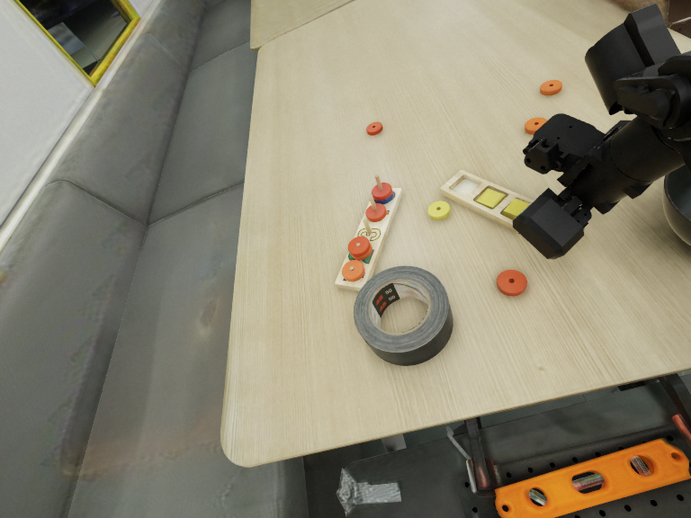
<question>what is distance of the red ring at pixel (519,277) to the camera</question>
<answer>18 in</answer>
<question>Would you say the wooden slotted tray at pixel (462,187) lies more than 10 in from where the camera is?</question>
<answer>Yes</answer>
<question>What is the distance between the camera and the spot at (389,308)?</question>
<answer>20 in</answer>
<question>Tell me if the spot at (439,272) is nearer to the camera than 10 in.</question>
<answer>No</answer>
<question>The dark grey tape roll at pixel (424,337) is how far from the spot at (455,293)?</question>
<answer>4 in</answer>
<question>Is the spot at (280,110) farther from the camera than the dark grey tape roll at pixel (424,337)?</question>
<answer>Yes</answer>
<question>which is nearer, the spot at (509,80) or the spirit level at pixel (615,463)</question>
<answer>The spirit level at pixel (615,463)</answer>
